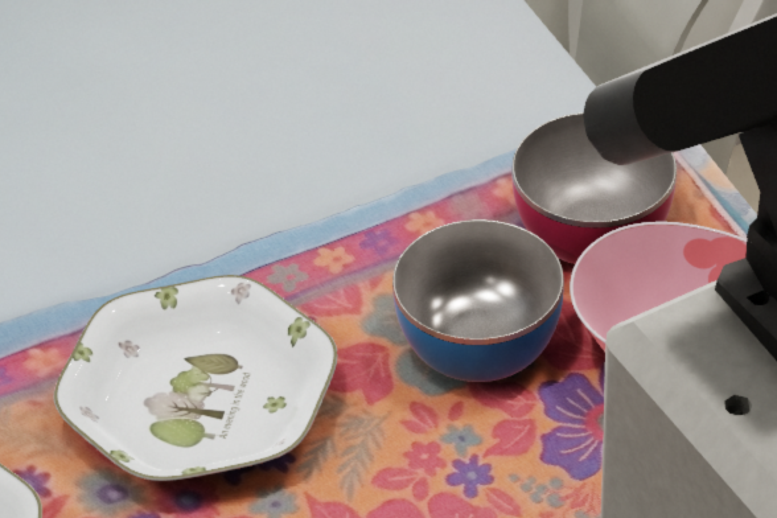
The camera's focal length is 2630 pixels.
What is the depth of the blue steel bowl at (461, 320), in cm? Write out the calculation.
Real span ≈ 12.0 cm
Edges: (393, 300), (562, 300)
Span in the image = 562 - 393 = 169 px
Depth = focal length × real span / span in the image = 2630 × 12.0 / 169 = 186.7 cm
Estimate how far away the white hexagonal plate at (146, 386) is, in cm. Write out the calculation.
Real span ≈ 20.3 cm
Edges: (55, 405), (336, 350)
Span in the image = √((336 - 55)² + (405 - 350)²) = 286 px
Depth = focal length × real span / span in the image = 2630 × 20.3 / 286 = 186.7 cm
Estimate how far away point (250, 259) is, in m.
2.01
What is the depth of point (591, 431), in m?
1.87
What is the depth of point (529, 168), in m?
2.01
